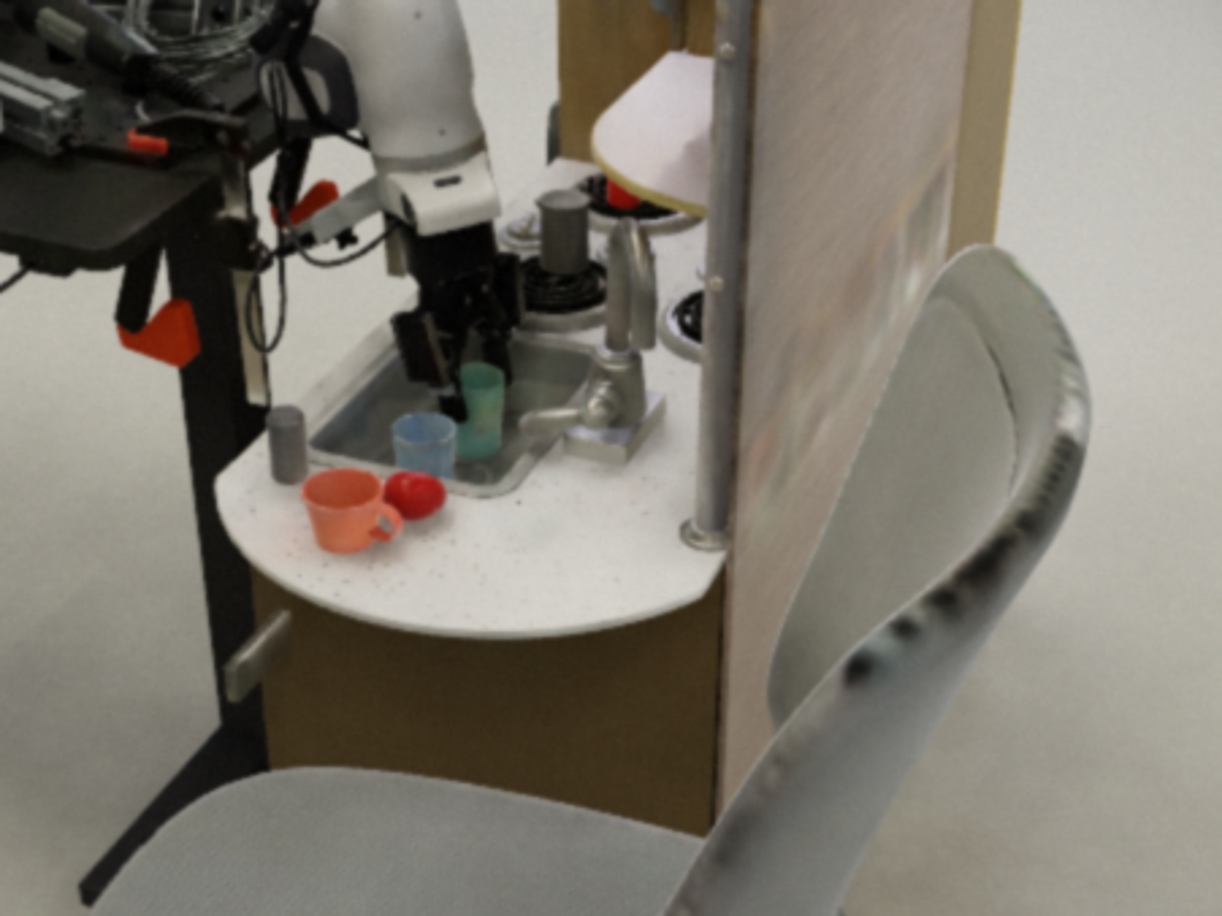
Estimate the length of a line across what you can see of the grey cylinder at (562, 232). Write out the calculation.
Actual size ≈ 7.1 cm
Opposite edges: (562, 189), (562, 273)
Size in pixels = 273 - 189 = 84 px
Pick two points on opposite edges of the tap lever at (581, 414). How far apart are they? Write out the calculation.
Actual size ≈ 7.4 cm
Opposite edges: (528, 434), (620, 400)
Size in pixels = √((620 - 528)² + (434 - 400)²) = 98 px
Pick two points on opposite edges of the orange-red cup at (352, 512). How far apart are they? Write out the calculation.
Actual size ≈ 6.4 cm
Opposite edges: (338, 469), (365, 550)
Size in pixels = √((365 - 338)² + (550 - 469)²) = 85 px
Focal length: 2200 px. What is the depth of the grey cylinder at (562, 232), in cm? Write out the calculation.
Distance from the camera = focal length × actual size / size in pixels = 2200 × 7.1 / 84 = 186.0 cm
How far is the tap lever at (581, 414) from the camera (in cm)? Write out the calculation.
Distance from the camera = focal length × actual size / size in pixels = 2200 × 7.4 / 98 = 166.1 cm
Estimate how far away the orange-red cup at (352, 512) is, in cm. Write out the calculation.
Distance from the camera = focal length × actual size / size in pixels = 2200 × 6.4 / 85 = 165.6 cm
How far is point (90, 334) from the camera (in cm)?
301.6
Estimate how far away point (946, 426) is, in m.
1.175
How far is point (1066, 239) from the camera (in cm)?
335.1
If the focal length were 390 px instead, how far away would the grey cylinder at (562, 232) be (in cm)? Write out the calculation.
Distance from the camera = focal length × actual size / size in pixels = 390 × 7.1 / 84 = 33.0 cm
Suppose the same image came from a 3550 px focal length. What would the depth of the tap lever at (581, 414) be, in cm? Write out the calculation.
Distance from the camera = focal length × actual size / size in pixels = 3550 × 7.4 / 98 = 268.1 cm
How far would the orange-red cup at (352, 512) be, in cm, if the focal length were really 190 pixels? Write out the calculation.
Distance from the camera = focal length × actual size / size in pixels = 190 × 6.4 / 85 = 14.3 cm
